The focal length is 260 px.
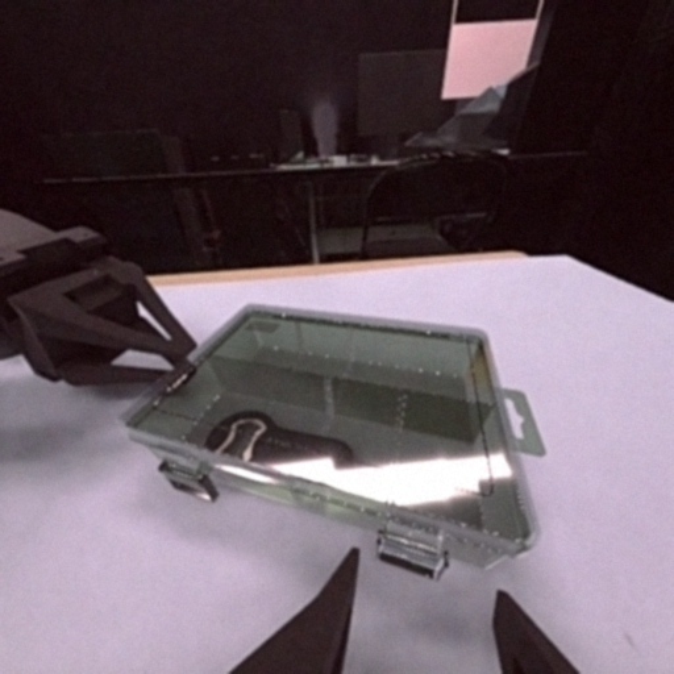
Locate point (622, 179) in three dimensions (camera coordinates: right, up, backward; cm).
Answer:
(108.1, 59.7, -98.3)

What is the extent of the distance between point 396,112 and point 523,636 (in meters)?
1.890

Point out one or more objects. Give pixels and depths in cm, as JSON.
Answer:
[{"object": "folding chair", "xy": [431, 191], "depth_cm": 78.3}, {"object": "clear plastic compartment box", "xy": [312, 394], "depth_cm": 14.5}]

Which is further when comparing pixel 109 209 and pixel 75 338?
pixel 109 209

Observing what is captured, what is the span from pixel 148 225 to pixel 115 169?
0.754 ft

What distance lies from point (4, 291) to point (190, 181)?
100.5cm

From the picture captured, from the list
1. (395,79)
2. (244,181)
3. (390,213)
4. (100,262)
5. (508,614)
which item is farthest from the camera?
(395,79)

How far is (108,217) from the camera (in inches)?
47.25

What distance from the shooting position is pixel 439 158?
27.18 inches

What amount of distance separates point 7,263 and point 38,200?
127.4 cm

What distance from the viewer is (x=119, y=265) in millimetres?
181

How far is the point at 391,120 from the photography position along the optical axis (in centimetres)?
142.9

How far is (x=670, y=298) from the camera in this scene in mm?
868

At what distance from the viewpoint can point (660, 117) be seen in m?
0.863

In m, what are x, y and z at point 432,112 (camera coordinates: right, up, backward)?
(0.523, 1.230, -1.421)

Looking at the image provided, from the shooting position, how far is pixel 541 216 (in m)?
1.149

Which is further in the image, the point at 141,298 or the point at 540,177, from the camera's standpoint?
the point at 540,177

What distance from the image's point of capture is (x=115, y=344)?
0.160 m
